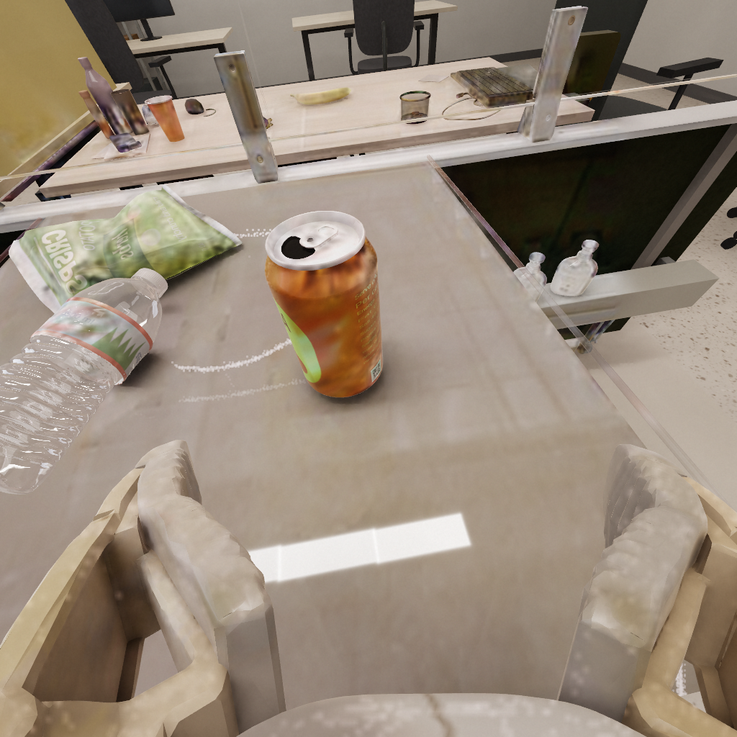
estimated depth of the clear water bottle at (116, 325):
24.9 cm
estimated depth of the spot at (358, 547):
18.7 cm
estimated depth of the spot at (222, 340):
29.9 cm
estimated depth of the spot at (735, 625):
6.1 cm
estimated depth of the spot at (439, 489):
20.3 cm
estimated depth of the orange soda can at (310, 260):
16.3 cm
extra depth of the spot at (653, 138) over the spot at (341, 324):
52.7 cm
